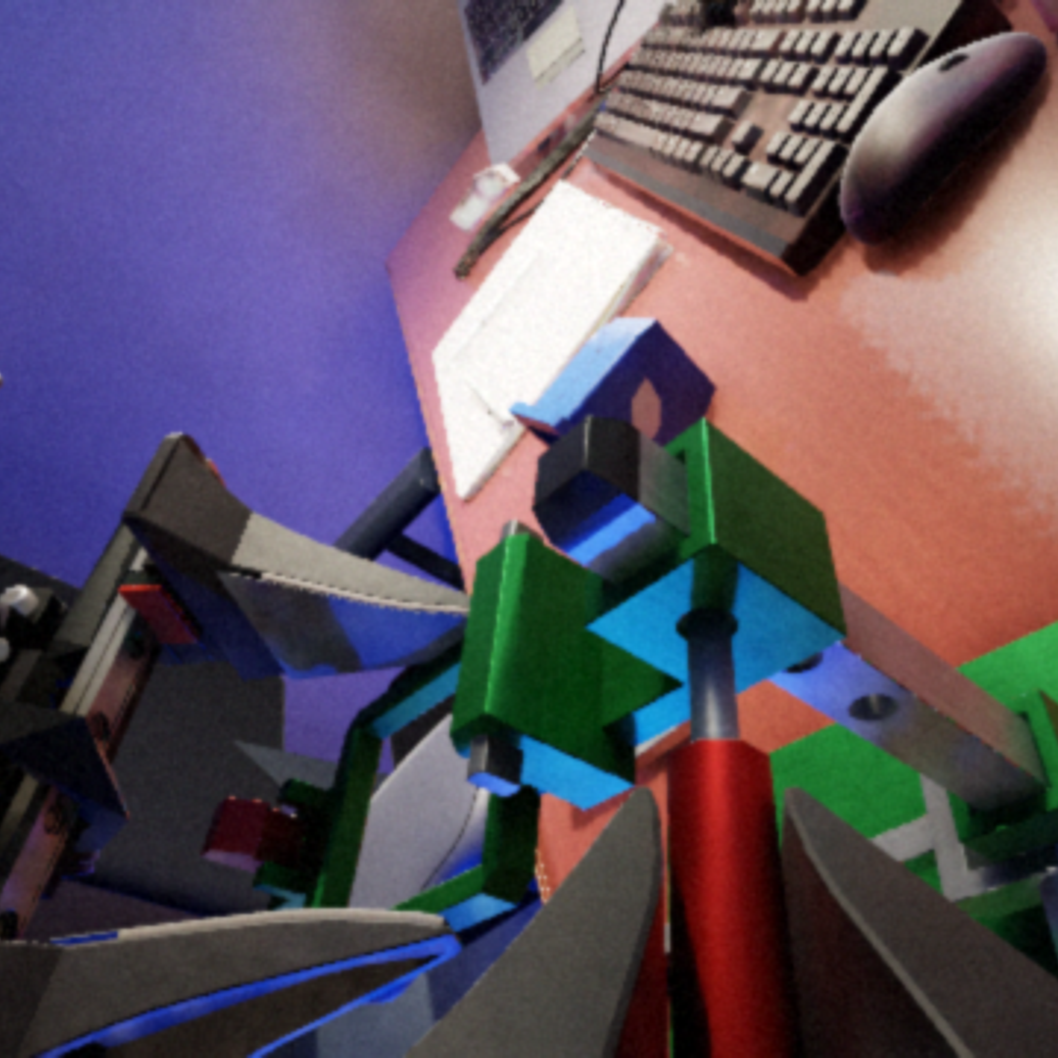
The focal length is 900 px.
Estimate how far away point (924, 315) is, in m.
0.36
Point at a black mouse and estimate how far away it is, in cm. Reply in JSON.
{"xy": [933, 124], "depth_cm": 36.8}
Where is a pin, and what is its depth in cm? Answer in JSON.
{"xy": [715, 953], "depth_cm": 8.7}
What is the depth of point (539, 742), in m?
0.13
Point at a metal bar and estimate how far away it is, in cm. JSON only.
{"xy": [847, 680], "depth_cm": 14.1}
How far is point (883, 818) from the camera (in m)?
0.24
